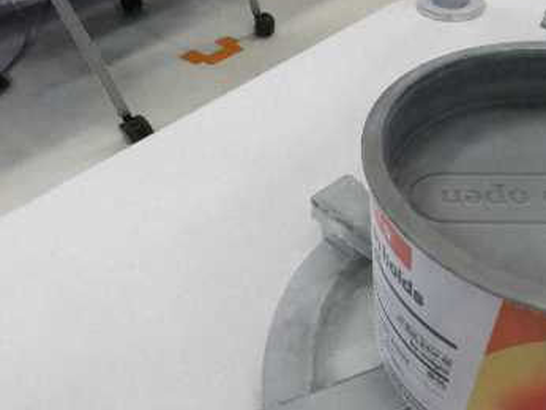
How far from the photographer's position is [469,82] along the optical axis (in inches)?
3.37

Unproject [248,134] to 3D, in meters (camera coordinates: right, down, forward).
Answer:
(-0.007, -0.032, 0.212)

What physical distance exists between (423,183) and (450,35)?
21.5cm

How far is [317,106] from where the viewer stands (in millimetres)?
220

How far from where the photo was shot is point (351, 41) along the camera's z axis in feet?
0.857

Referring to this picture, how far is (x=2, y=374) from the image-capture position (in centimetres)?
14.7

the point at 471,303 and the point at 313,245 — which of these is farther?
the point at 313,245

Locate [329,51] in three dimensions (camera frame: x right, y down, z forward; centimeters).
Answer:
(3.6, -8.7, 25.7)

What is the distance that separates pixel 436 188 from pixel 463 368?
0.104 ft

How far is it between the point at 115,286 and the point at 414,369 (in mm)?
115

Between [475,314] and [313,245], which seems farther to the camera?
[313,245]

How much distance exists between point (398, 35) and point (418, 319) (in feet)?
0.770

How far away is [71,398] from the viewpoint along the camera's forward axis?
0.136 meters

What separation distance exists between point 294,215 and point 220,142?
0.194 feet

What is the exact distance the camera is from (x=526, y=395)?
57mm

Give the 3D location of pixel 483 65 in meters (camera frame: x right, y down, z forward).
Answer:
(0.043, -0.028, 0.084)

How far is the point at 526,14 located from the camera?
0.258 metres

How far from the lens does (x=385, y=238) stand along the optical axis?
2.56 inches

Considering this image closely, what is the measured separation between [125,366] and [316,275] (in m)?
0.062

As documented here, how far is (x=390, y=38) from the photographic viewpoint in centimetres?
25.8
